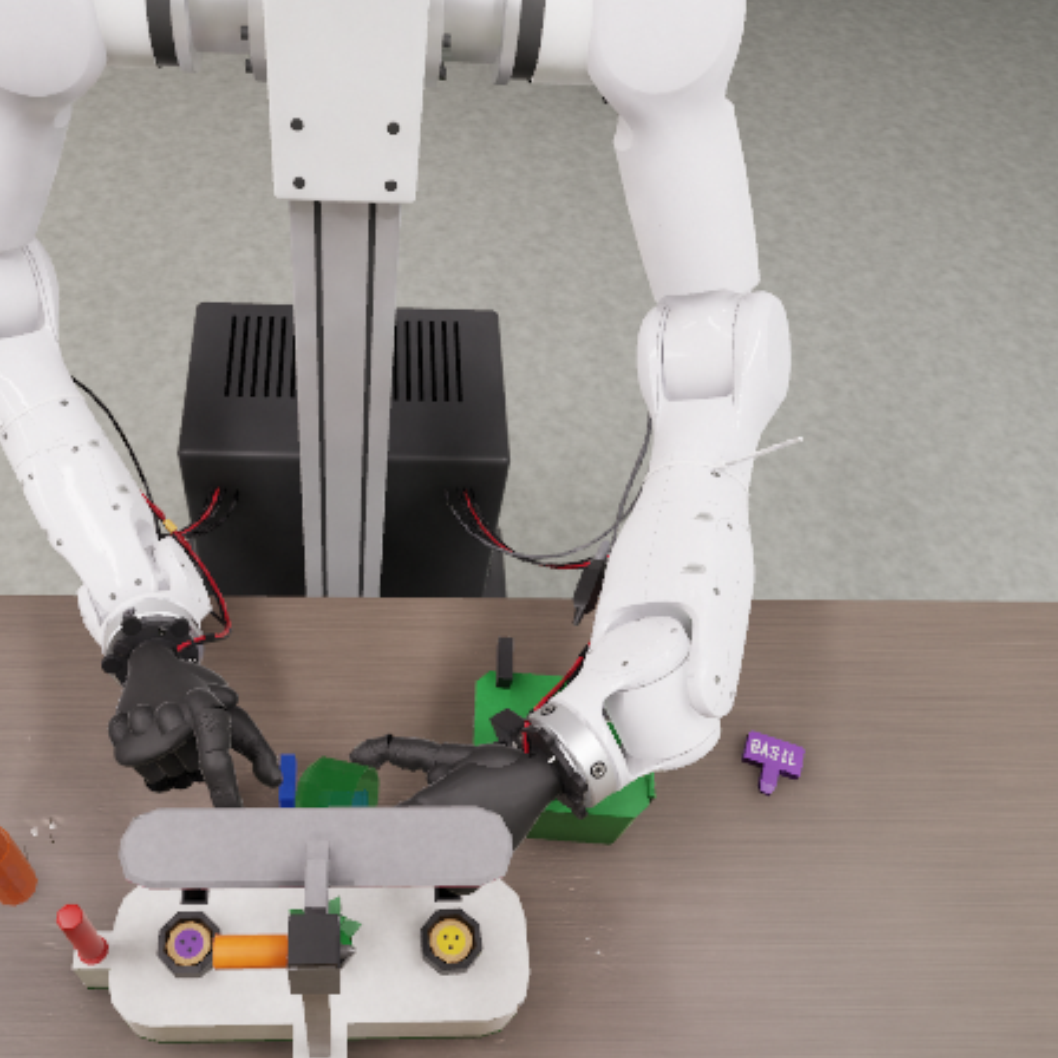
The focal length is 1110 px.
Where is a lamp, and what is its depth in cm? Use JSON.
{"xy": [180, 837], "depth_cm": 66.8}
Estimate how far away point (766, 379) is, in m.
0.905
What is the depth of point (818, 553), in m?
2.090
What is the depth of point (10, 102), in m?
0.805
